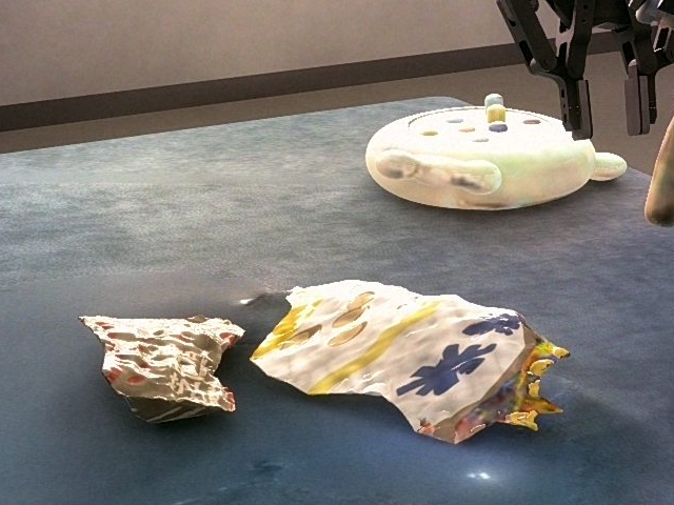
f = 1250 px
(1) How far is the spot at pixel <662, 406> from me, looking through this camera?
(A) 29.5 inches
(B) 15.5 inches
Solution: (A) 29.5 inches
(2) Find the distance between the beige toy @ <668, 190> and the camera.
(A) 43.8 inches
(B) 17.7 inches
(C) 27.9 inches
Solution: (C) 27.9 inches
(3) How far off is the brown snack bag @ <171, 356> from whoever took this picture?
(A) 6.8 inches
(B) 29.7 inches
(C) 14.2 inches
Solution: (B) 29.7 inches
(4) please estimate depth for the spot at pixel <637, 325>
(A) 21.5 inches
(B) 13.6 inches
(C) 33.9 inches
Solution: (C) 33.9 inches
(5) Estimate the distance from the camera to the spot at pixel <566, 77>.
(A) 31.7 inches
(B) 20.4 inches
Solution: (A) 31.7 inches
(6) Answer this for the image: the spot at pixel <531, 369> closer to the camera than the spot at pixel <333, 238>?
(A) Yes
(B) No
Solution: (A) Yes
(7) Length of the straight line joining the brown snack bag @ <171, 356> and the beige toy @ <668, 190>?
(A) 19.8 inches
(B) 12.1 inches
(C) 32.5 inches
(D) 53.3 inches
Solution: (B) 12.1 inches
